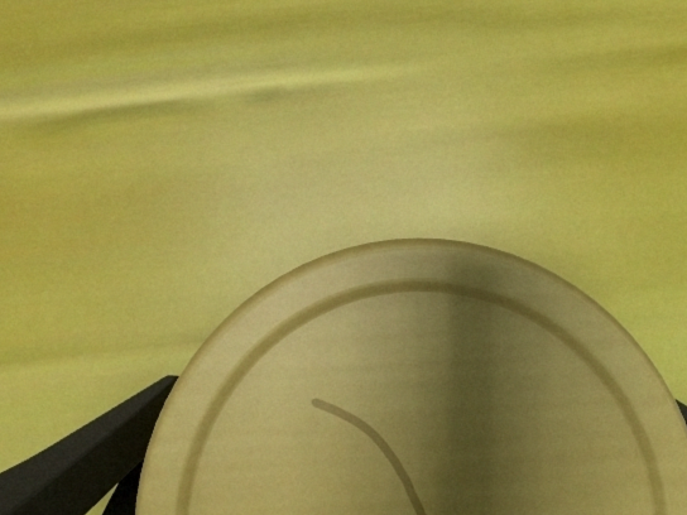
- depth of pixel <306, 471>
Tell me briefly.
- It's roughly 7.3 cm from the lens.
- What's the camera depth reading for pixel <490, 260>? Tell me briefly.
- Depth: 7.0 cm.
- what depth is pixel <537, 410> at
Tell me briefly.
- It's 7.0 cm away.
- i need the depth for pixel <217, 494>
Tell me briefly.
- About 7.5 cm.
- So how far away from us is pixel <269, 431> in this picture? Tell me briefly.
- It's 7.4 cm away.
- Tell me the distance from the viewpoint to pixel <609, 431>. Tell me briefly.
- I'd say 6.8 cm.
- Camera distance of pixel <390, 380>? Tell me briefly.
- Close to 7.2 cm.
